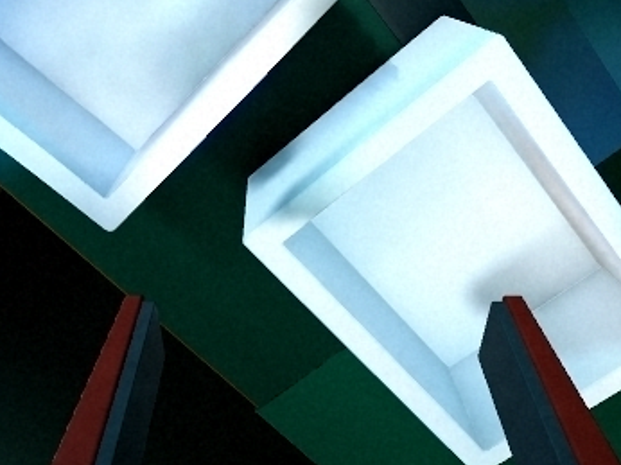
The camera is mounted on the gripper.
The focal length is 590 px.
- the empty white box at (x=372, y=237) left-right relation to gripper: right
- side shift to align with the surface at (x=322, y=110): right by 0.7 in
